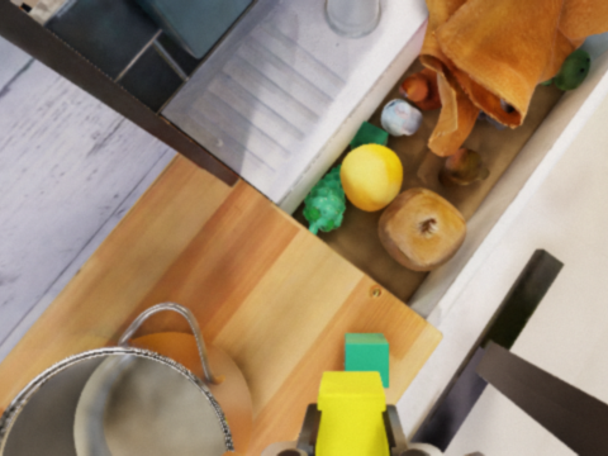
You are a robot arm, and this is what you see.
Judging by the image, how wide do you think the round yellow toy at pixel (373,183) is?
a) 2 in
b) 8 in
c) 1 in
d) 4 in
a
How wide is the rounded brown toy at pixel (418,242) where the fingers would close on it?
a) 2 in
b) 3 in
b
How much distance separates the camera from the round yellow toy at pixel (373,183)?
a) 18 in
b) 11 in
b
